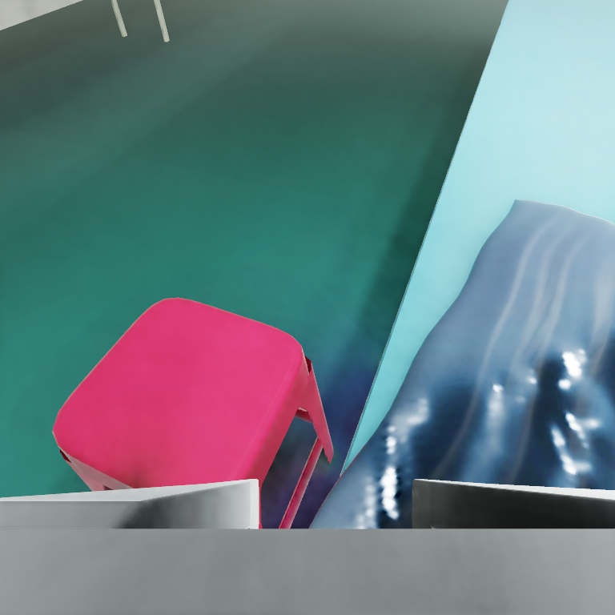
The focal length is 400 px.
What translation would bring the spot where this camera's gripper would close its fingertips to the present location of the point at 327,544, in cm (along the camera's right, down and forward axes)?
(-0.6, -3.4, -7.6)

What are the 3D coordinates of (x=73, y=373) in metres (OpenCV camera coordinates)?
(-0.630, 0.178, 1.088)

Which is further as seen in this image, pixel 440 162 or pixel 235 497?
pixel 440 162

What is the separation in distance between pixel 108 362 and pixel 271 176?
129.5cm

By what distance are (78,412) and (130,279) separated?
2.884 ft

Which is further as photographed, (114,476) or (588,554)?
(114,476)

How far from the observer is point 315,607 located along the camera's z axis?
29 millimetres

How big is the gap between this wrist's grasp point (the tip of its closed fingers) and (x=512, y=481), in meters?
0.12

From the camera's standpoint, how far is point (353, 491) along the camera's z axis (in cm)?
19.3

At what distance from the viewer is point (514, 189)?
0.37m

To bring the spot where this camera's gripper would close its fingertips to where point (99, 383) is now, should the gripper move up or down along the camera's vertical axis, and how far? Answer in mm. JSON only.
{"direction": "down", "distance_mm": 49}

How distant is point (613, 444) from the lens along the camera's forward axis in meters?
0.20

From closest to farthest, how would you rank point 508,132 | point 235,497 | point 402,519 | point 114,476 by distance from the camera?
point 235,497 < point 402,519 < point 508,132 < point 114,476

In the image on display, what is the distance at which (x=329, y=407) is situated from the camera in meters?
1.00

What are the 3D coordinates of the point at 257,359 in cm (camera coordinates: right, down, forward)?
(-6.9, 7.2, 55.8)

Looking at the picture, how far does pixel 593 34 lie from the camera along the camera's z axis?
634 millimetres

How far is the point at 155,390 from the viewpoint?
53.3cm

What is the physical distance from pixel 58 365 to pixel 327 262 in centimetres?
84.3

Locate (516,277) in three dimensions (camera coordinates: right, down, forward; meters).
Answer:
(0.141, -0.020, 0.272)

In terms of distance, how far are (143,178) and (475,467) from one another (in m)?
1.80

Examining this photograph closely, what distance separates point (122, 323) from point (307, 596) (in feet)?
4.24

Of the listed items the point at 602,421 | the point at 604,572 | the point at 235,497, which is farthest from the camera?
the point at 602,421

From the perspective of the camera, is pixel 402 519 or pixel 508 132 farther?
pixel 508 132

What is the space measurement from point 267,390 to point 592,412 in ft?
1.24

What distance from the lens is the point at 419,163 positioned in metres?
1.72

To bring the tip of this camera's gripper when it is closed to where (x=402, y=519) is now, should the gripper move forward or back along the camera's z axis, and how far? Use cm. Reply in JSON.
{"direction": "forward", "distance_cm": 7.1}

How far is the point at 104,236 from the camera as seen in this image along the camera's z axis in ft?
4.79
